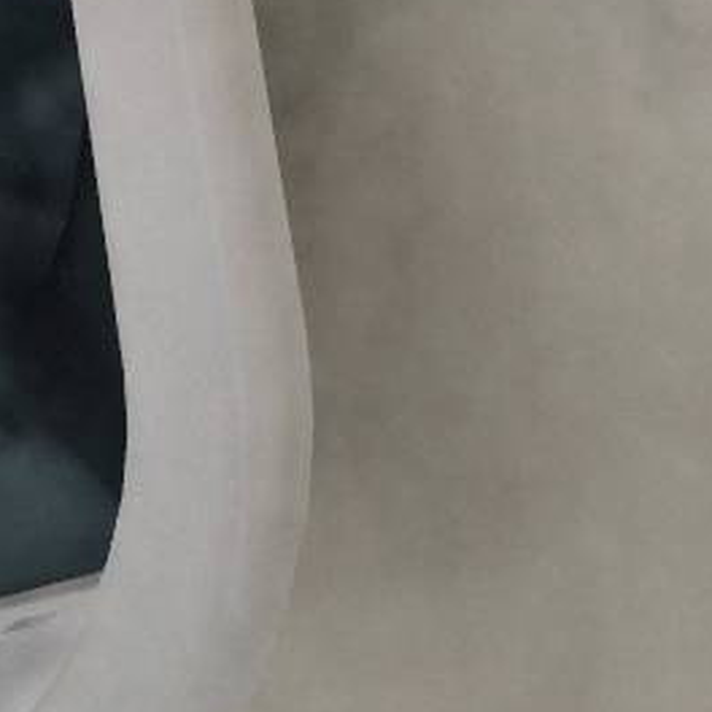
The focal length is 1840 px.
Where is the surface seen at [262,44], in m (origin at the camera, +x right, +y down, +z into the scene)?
(-0.012, -0.042, 0.247)

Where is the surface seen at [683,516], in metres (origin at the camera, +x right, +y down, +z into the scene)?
(0.040, 0.019, 0.222)

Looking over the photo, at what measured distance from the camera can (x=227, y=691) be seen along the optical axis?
0.125m

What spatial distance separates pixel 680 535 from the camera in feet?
0.729

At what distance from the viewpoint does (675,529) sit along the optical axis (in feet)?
0.730

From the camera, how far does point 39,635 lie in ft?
0.679

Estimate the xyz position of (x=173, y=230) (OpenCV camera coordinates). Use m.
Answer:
(-0.013, -0.009, 0.128)

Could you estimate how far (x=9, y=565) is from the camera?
0.580 feet

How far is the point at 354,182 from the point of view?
0.240 m

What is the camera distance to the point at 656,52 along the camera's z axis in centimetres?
23.3

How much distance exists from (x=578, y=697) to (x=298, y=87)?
3.42 inches

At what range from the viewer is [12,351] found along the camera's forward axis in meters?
0.173

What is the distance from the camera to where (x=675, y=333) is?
22.6 cm
